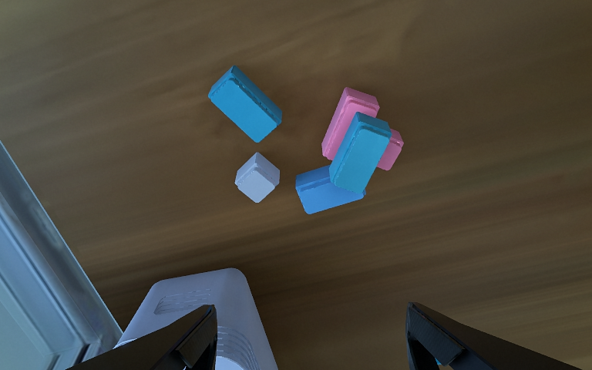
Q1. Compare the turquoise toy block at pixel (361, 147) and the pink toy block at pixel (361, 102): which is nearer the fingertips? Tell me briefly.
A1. Nearer: the turquoise toy block

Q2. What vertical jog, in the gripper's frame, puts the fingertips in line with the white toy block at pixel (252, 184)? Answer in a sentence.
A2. Move 1.2 cm up.

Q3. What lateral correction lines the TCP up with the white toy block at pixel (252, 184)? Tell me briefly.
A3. 3.3 cm to the left or so.

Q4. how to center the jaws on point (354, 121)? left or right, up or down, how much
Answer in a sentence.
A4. Correction is 2.6 cm to the right and 5.4 cm up.

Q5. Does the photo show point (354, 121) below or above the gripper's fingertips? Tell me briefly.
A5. In the photo, point (354, 121) is above the gripper's fingertips.

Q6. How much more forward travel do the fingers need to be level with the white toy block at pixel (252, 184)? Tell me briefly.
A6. 12.7 cm more.

